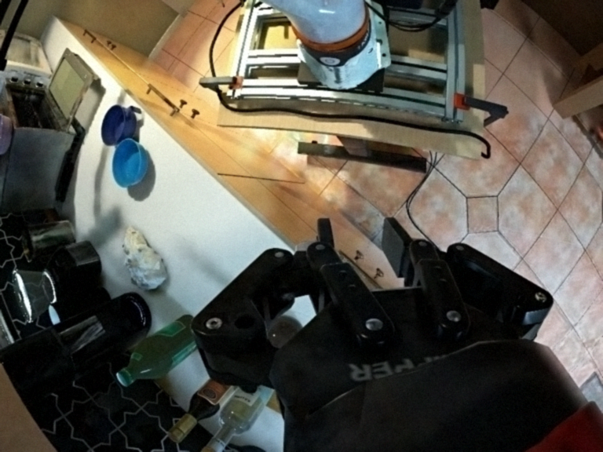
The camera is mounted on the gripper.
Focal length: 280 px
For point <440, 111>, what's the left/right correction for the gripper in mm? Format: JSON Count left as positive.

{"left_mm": -241}

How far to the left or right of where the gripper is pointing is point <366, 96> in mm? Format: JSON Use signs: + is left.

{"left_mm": -95}

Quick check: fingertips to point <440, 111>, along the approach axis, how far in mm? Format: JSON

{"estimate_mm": 365}

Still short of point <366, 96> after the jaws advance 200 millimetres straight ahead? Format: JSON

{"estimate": true}

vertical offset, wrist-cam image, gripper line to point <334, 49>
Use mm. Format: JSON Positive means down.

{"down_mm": -175}

